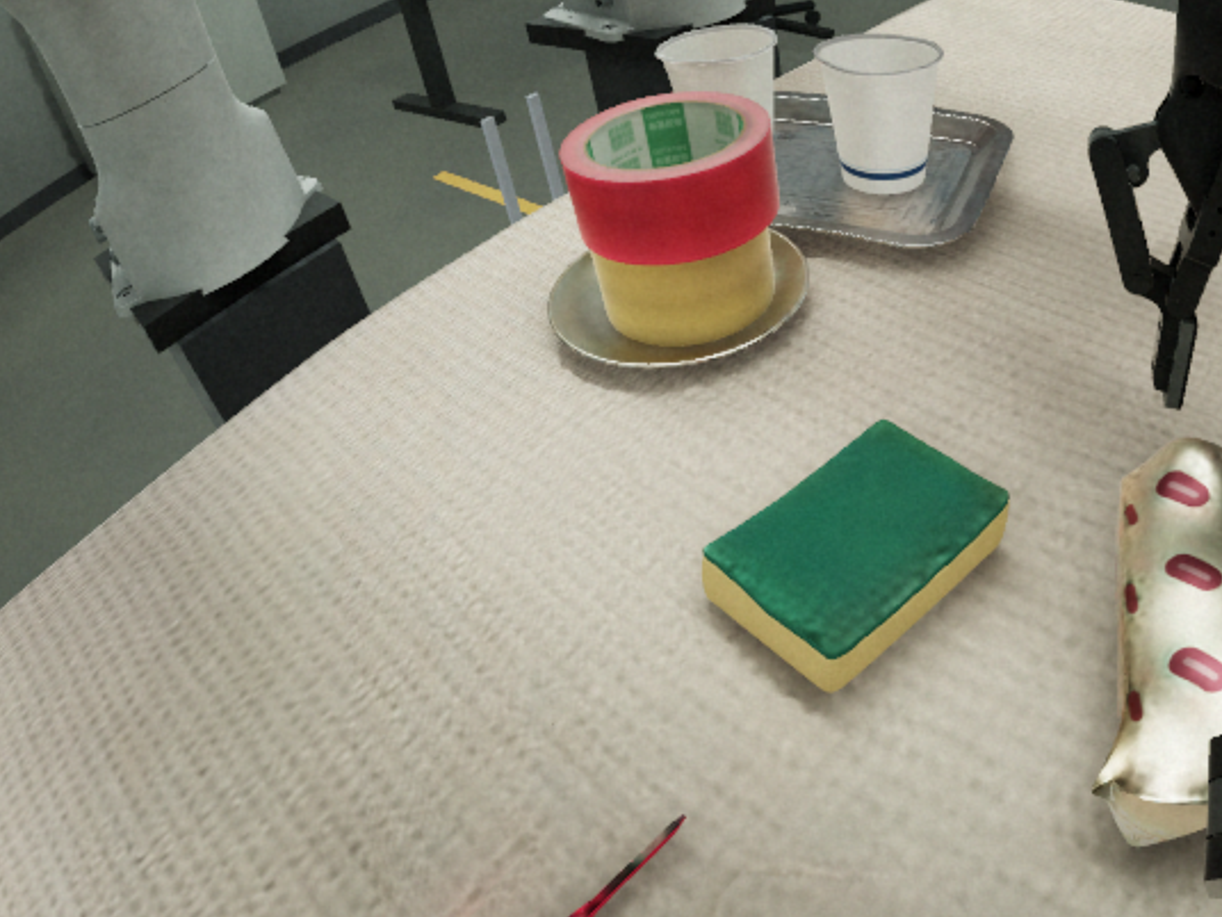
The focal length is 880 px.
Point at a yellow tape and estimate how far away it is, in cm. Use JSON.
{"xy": [694, 290], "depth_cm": 41.4}
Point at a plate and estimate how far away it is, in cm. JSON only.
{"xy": [591, 338], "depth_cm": 45.4}
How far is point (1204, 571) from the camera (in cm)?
24.5
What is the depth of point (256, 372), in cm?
59.8
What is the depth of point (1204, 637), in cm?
22.9
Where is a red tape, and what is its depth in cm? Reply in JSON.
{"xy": [719, 169], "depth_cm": 36.8}
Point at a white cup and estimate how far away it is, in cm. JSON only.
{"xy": [874, 153], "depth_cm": 49.3}
